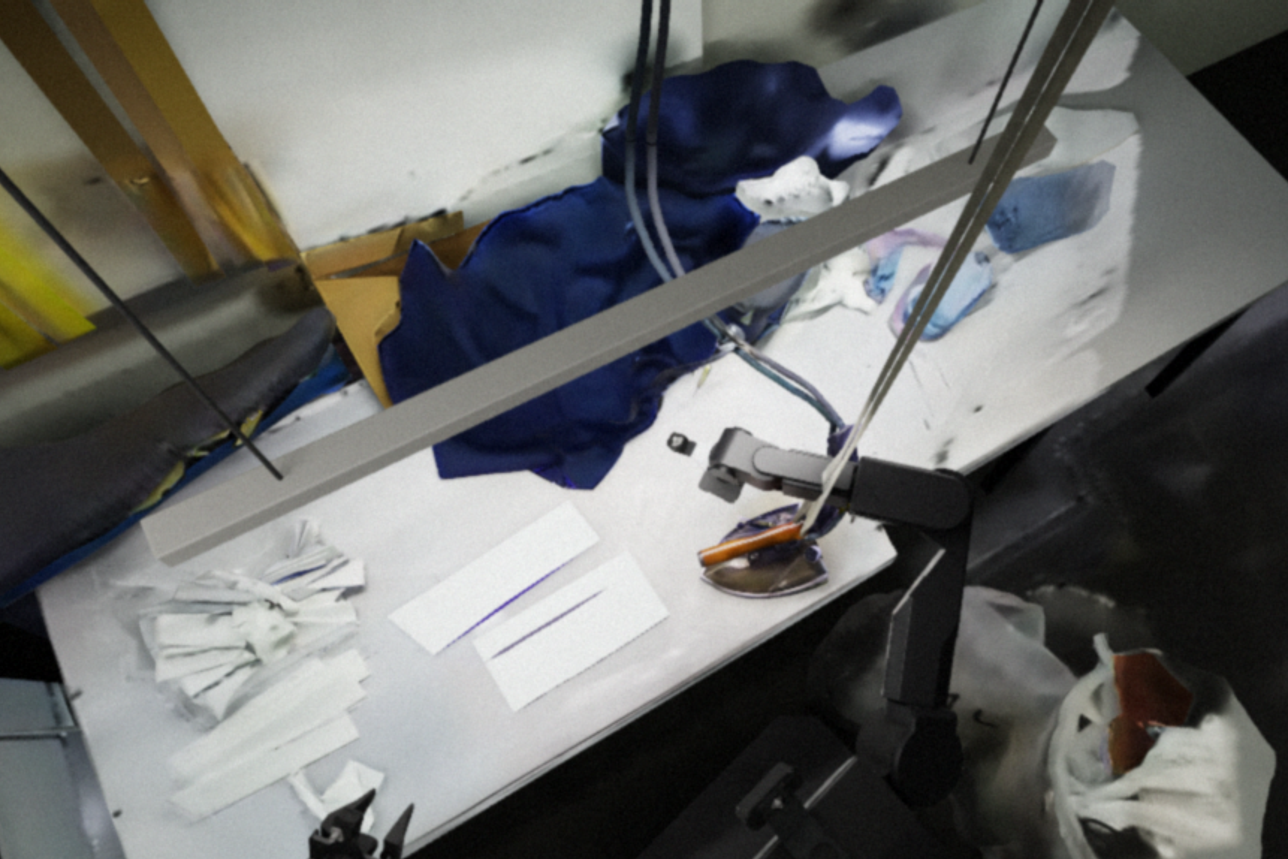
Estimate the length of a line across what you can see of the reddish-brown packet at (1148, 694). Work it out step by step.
Physical span ≈ 20.7 cm
Edges: (1142, 761), (1152, 654)
Span in the image = √((1152 − 1142)² + (761 − 654)²) = 107 px
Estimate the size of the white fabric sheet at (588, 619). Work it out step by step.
Physical span ≈ 29.7 cm
Edges: (493, 677), (649, 583)
Span in the image = √((649 − 493)² + (677 − 583)²) = 182 px
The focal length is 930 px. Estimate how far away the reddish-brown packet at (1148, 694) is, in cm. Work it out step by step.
Depth = focal length × physical span ÷ span in the image = 930 × 20.7 ÷ 107 = 179.9 cm
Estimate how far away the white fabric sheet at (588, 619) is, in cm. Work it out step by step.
Depth = focal length × physical span ÷ span in the image = 930 × 29.7 ÷ 182 = 151.8 cm
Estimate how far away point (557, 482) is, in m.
1.67
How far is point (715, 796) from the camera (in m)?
1.97
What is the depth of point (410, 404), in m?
0.99
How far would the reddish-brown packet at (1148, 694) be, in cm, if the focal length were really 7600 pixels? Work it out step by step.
Depth = focal length × physical span ÷ span in the image = 7600 × 20.7 ÷ 107 = 1470.3 cm
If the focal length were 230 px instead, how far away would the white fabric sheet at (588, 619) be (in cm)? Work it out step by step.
Depth = focal length × physical span ÷ span in the image = 230 × 29.7 ÷ 182 = 37.5 cm
